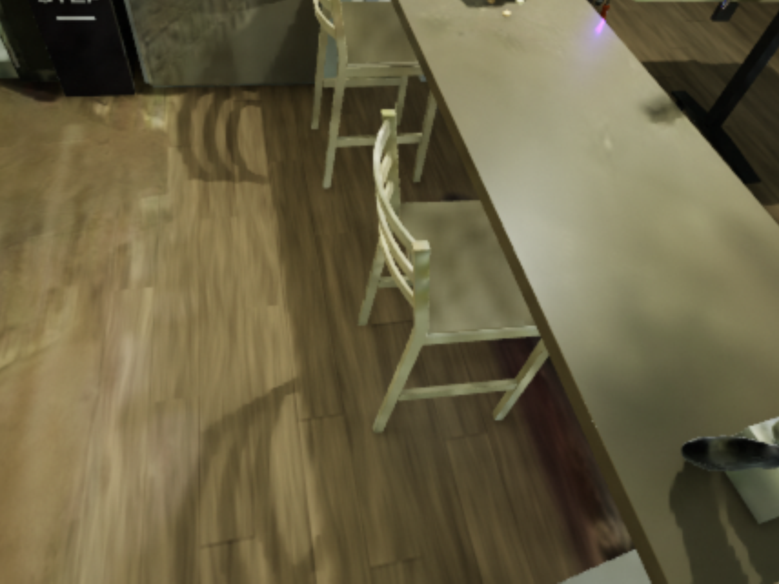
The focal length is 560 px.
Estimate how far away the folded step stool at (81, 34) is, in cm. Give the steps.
True size ~ 32.4 cm
Endpoints: (45, 44), (118, 24)
Apparent size = sqrt((118 - 45)**2 + (44 - 24)**2) = 76 px
Distance = focal length * true size / apparent size = 560 * 32.4 / 76 = 238.7 cm
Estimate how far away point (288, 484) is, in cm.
166.4
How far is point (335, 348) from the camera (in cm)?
196.4
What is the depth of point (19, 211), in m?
2.181
